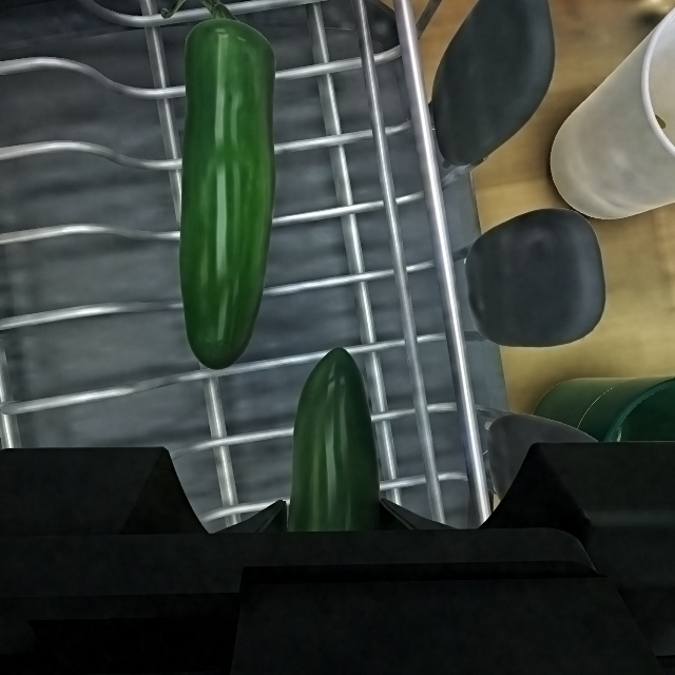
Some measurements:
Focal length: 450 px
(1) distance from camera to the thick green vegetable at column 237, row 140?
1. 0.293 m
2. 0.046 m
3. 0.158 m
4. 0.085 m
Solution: 3
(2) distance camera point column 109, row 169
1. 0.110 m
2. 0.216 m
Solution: 2
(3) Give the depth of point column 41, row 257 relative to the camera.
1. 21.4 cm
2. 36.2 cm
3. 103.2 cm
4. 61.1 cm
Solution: 1
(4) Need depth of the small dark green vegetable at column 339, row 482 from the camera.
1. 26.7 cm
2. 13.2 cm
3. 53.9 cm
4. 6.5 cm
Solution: 2
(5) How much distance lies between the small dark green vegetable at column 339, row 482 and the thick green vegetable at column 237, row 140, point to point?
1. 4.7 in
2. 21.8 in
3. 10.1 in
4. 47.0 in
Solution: 1
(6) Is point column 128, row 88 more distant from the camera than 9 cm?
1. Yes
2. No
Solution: 1
